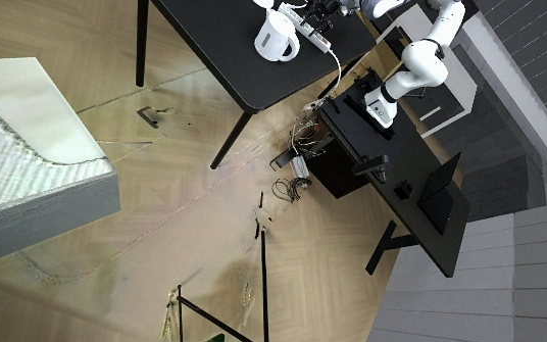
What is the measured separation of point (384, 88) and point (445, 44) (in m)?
0.320

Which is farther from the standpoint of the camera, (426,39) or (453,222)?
(453,222)

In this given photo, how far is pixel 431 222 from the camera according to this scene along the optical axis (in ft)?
4.422

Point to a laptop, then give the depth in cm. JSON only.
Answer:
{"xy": [438, 209], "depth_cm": 140.0}

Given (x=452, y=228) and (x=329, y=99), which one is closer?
(x=329, y=99)

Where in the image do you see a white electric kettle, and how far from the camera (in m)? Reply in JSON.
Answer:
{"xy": [271, 48], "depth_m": 1.158}

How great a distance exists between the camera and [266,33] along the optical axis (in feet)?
3.676

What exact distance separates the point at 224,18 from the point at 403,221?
1295 millimetres

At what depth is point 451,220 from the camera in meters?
1.456

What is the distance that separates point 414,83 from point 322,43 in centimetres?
54.8

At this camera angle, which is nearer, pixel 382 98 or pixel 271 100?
pixel 271 100

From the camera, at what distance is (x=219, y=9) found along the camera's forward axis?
1202 millimetres

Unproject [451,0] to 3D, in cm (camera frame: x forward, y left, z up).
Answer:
(102.2, -77.2, 74.8)

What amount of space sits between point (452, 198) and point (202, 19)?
170.6 cm

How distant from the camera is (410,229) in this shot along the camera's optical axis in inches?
49.87

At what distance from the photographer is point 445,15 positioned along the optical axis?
1045 mm

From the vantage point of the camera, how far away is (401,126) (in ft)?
5.048

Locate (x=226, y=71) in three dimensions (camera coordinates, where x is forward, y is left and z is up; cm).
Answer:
(108.9, 18.2, 39.5)

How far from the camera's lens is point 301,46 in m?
1.368
